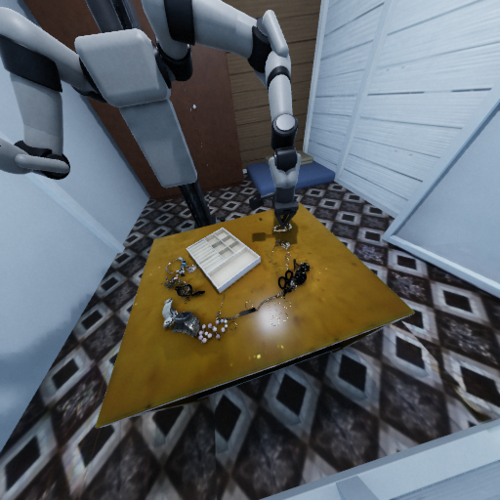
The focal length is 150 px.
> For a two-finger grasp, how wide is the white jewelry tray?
approx. 157 millimeters
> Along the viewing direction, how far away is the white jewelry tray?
approx. 454 millimeters
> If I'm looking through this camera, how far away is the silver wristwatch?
approx. 339 millimeters
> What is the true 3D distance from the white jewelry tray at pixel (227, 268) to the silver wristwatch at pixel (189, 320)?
approx. 173 millimeters
